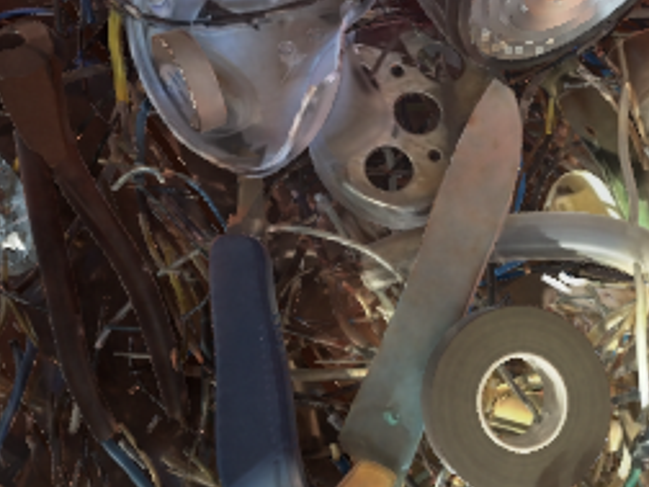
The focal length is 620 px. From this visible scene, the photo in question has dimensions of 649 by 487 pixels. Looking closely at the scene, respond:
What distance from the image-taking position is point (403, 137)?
0.280 meters

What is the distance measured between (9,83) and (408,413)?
22.2 cm

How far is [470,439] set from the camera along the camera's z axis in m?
0.230

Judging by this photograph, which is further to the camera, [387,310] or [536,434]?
[387,310]

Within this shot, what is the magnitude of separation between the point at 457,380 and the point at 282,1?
0.685 ft

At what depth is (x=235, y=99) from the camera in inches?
12.88

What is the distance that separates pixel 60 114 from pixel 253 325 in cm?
13.0

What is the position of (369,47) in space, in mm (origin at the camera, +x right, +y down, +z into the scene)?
(23, -93, 289)

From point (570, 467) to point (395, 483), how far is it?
0.217 ft

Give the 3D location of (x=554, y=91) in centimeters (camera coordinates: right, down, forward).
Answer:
(12.1, -7.9, 30.4)

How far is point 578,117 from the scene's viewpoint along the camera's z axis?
298 mm

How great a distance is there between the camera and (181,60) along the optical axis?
0.937ft

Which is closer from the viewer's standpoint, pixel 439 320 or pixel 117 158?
pixel 439 320

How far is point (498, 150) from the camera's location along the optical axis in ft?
0.876

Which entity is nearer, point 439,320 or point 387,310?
point 439,320

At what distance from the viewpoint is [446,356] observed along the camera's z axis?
9.28 inches

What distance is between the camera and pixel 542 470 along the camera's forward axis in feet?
0.748
